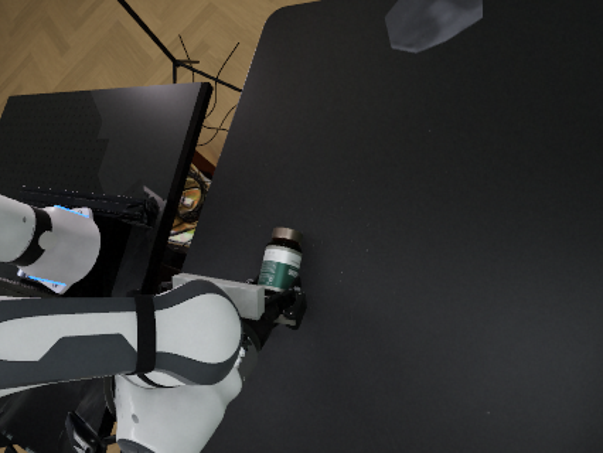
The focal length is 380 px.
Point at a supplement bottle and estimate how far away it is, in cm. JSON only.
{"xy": [276, 262], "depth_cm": 62.5}
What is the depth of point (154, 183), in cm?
86.5
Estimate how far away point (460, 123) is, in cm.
64.2
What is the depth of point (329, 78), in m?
0.776
